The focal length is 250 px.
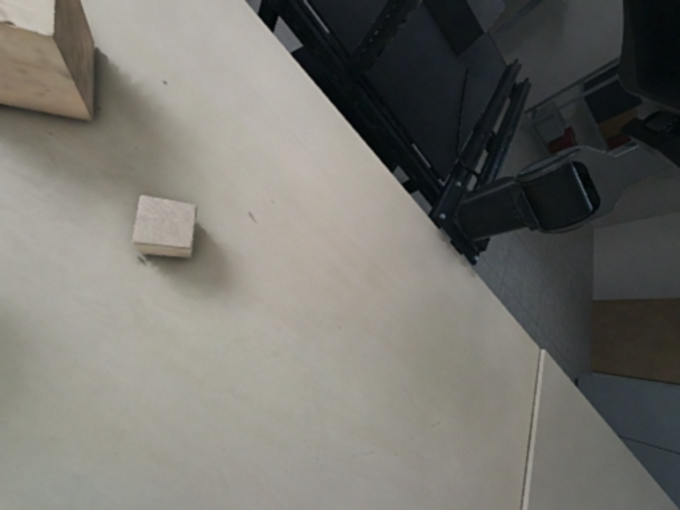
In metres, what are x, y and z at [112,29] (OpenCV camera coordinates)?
(-0.216, -0.213, 0.236)

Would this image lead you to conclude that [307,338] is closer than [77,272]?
No

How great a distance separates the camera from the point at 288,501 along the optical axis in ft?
0.79

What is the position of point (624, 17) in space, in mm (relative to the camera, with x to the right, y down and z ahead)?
(97, -81, 85)

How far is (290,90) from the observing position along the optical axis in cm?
33.1

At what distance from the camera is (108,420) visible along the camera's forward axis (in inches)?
7.36

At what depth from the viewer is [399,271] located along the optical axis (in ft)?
1.23

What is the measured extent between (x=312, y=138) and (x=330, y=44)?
8.21 inches

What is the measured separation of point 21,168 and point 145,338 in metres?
0.16

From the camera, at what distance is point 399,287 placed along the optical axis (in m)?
0.37

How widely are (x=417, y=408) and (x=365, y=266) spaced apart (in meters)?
0.21

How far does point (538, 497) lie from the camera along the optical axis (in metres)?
0.44

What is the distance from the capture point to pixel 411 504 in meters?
0.31

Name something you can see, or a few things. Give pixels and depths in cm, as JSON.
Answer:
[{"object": "wooden cube", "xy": [177, 221], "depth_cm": 19.9}]

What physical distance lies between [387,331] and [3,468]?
33.5 cm

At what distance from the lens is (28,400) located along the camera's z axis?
16.9 centimetres

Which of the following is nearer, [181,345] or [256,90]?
[181,345]

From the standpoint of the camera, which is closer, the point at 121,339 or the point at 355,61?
the point at 121,339
